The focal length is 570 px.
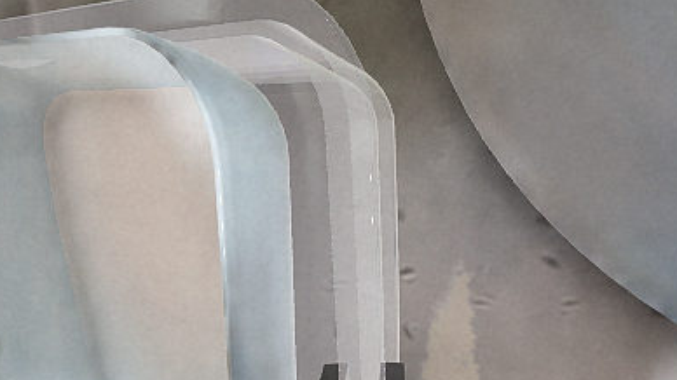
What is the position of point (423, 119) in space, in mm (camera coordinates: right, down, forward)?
(25, -20, 168)

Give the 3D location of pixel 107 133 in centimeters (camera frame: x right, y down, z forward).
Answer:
(-8.3, -2.0, 22.2)

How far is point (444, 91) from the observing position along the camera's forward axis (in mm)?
164

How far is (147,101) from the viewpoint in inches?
8.15

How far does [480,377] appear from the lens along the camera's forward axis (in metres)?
0.167

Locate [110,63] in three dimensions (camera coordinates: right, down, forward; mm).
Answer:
(-68, -37, 186)

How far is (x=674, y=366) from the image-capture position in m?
0.135

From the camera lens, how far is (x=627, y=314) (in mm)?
141

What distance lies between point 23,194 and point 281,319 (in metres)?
0.132

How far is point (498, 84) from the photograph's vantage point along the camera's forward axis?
132 millimetres

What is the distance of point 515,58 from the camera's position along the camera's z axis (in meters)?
0.130

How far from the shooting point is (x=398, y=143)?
17.4 centimetres

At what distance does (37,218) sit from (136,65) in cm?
9.6

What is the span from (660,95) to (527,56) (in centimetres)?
2.9

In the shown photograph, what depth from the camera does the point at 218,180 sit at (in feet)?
0.451
